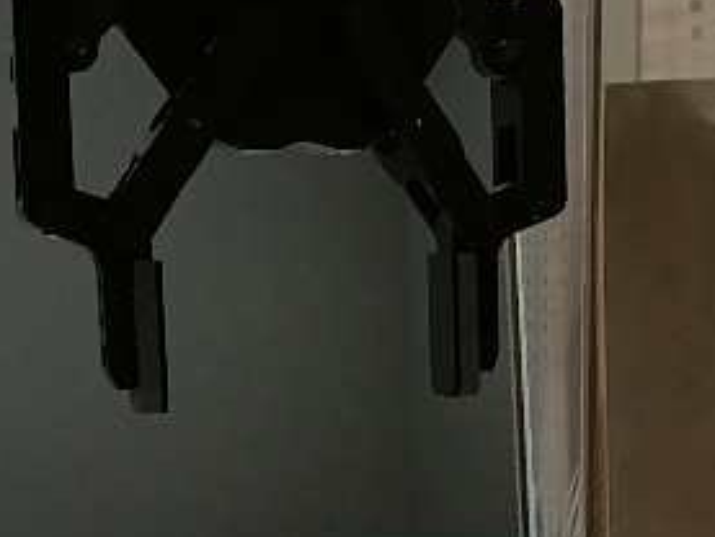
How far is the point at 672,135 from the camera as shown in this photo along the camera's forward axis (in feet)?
1.597

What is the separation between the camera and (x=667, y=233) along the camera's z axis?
48.8cm

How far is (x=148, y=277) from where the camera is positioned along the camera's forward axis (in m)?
0.419

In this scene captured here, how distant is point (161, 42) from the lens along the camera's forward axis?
1.381 ft

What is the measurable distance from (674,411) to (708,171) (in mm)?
69

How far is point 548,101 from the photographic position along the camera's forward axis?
44.4cm

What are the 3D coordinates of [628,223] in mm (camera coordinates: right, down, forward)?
(79, -13, 497)

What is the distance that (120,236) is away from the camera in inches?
16.39

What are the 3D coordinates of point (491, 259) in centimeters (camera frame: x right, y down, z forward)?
(3.5, -0.2, 44.5)

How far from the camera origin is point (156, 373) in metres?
0.419

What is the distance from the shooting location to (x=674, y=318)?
1.595ft

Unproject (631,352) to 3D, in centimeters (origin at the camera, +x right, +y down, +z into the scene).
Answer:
(8.0, 2.4, 49.6)

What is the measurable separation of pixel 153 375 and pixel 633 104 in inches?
6.61

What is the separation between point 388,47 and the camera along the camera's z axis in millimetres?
425
